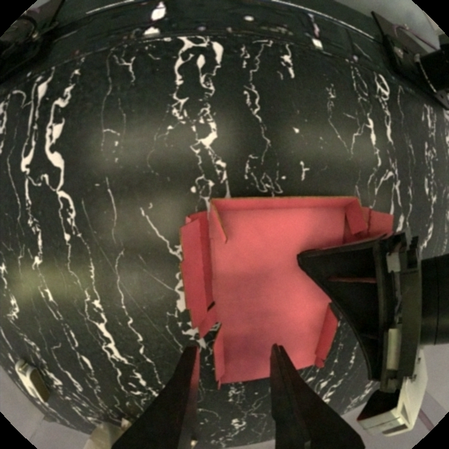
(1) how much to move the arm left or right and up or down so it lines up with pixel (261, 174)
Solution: right: 24 mm / up: 117 mm
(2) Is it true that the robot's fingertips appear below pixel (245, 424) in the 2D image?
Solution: no
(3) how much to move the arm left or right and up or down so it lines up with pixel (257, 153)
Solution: right: 21 mm / up: 134 mm
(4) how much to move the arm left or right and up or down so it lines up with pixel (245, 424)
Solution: right: 31 mm / down: 281 mm
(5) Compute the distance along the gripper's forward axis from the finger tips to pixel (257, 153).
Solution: 70 mm
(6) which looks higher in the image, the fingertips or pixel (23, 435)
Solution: the fingertips
